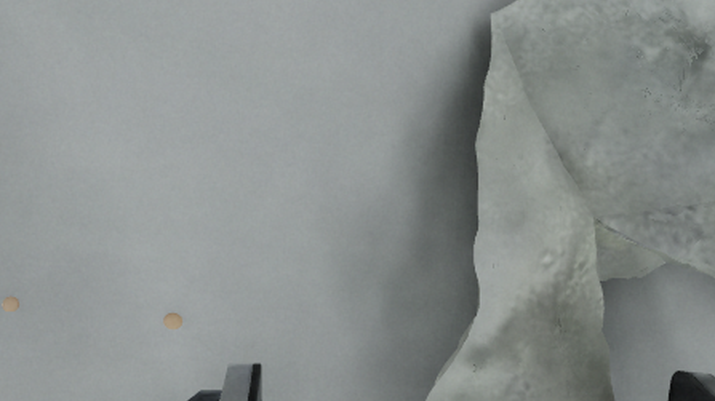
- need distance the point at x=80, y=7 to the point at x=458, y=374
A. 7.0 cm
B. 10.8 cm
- B.
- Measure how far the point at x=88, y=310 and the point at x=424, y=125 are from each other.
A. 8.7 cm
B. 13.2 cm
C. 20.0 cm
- A.
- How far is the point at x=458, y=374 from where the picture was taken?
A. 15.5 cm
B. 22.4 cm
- A.
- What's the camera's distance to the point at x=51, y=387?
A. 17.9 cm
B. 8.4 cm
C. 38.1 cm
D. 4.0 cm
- A.
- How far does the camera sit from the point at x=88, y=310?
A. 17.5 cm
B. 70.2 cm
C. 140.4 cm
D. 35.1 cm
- A.
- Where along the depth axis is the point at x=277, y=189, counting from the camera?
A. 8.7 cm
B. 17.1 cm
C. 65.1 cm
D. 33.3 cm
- B.
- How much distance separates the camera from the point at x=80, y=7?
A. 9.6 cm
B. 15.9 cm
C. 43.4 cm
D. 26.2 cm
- B.
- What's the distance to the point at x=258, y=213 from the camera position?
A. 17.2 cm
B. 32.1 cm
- A.
